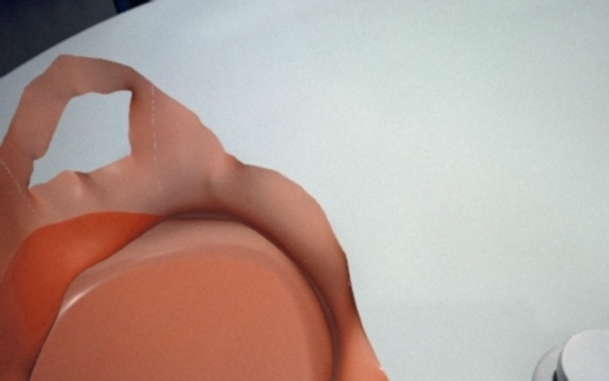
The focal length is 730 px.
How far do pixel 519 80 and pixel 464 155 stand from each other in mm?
101

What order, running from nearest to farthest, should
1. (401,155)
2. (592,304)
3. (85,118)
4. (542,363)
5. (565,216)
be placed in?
1. (542,363)
2. (592,304)
3. (565,216)
4. (401,155)
5. (85,118)

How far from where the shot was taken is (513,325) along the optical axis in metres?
0.450

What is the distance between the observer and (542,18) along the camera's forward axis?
65.8 centimetres

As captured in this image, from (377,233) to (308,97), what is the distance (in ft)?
0.512

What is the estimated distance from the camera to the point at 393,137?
1.865 feet

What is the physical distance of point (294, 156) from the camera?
0.562 meters

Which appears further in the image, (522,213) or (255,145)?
(255,145)

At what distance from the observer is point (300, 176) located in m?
0.547

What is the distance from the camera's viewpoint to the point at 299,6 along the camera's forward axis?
696mm

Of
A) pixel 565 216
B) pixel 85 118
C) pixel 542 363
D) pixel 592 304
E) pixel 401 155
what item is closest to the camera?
pixel 542 363

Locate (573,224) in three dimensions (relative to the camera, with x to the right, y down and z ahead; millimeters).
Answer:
(185, 23, 500)

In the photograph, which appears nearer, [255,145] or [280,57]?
[255,145]

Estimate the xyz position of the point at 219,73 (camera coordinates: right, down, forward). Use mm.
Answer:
(-75, -103, 637)

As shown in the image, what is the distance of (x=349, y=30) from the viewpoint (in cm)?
66.6

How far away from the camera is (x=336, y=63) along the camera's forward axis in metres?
0.635

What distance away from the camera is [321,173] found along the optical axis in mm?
548

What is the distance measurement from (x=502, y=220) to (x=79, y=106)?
361 millimetres

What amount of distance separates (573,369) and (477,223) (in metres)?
0.189

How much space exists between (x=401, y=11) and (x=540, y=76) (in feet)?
0.489

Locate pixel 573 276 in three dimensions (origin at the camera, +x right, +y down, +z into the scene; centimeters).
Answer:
(17.5, 5.6, 47.1)

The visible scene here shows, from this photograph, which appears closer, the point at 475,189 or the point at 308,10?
the point at 475,189

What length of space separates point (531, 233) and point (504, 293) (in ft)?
0.178
